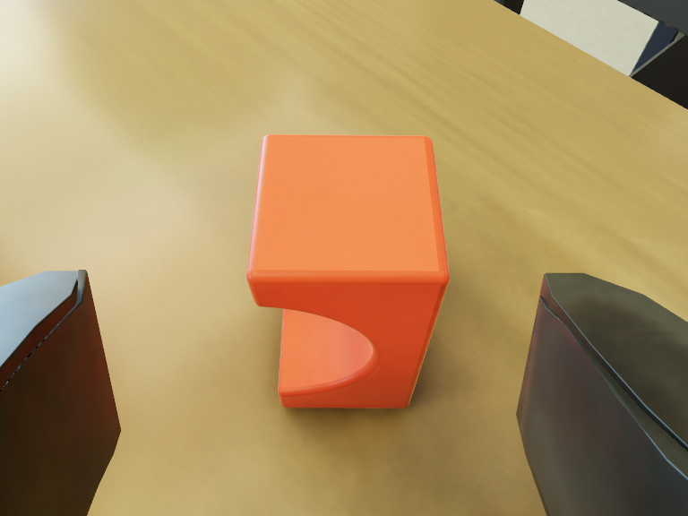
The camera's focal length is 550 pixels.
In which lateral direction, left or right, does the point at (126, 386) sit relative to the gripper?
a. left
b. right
a. left
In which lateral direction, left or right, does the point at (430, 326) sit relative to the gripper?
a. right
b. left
a. right
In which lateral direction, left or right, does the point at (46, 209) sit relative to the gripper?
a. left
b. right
a. left
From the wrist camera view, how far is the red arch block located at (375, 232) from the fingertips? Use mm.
21 millimeters
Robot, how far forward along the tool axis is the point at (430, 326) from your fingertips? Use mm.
18 millimeters
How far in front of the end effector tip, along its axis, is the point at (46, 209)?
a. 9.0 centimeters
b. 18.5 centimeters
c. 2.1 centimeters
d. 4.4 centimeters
a. 9.0 centimeters
